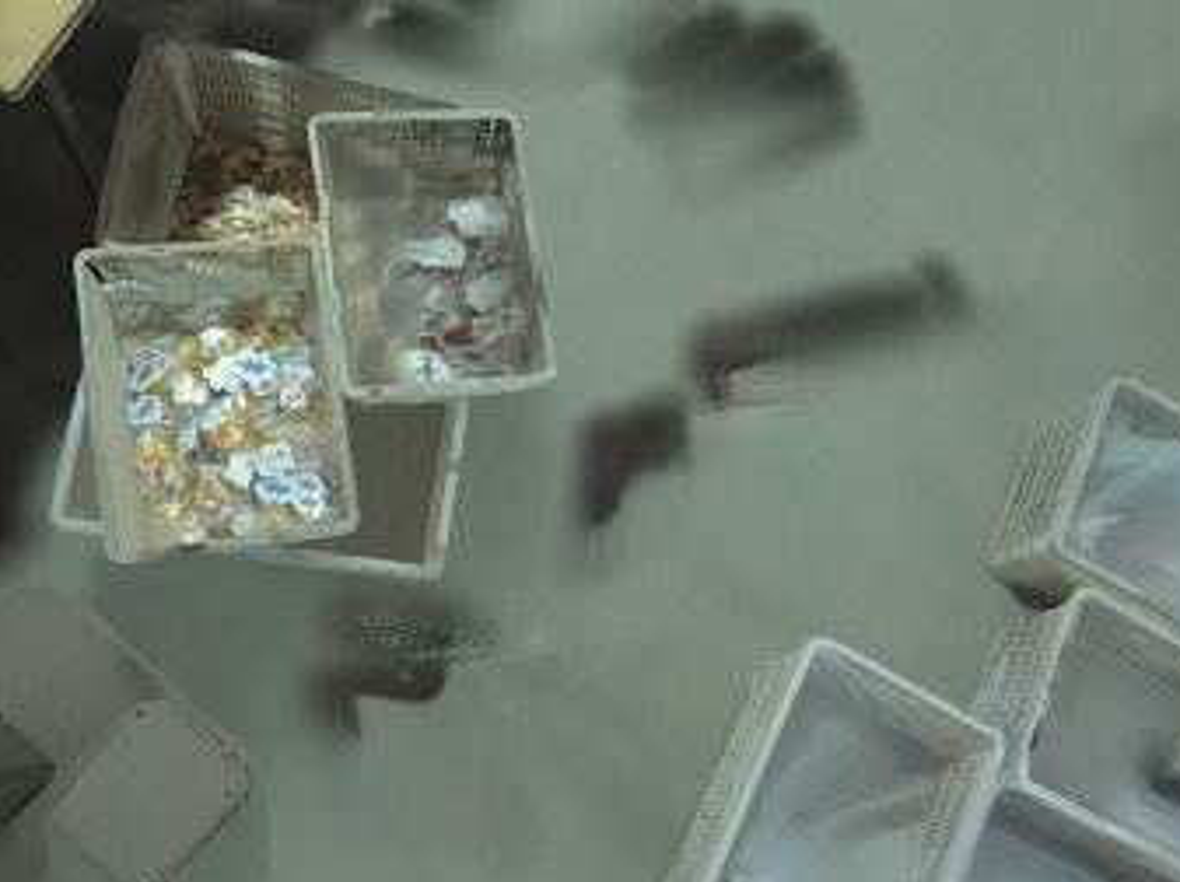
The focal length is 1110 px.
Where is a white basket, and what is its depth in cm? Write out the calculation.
Pixel: (103, 369)
Edges: (196, 242), (233, 548)
Size in the image = sqrt((233 - 196)**2 + (548 - 242)**2) = 308 px
Real size ~ 47.7 cm
Distance = focal length * real size / size in the image = 1110 * 47.7 / 308 = 171.9 cm
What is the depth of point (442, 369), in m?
1.896
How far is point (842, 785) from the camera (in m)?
2.082
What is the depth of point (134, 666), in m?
1.793
